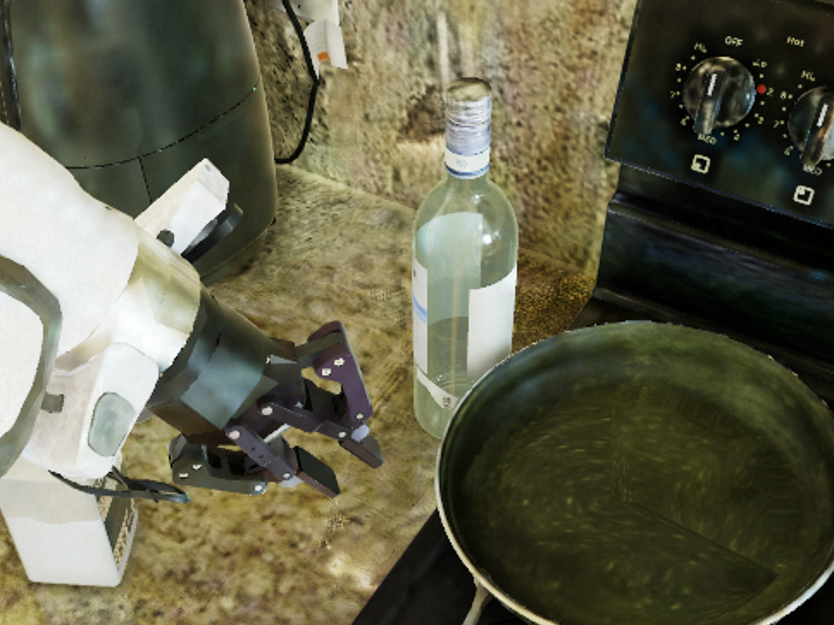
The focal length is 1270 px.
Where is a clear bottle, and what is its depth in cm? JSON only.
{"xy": [445, 231], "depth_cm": 86.8}
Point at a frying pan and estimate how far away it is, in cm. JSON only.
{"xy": [683, 446], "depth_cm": 90.3}
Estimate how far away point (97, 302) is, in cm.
59.9
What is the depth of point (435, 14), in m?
1.055
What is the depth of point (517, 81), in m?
1.052
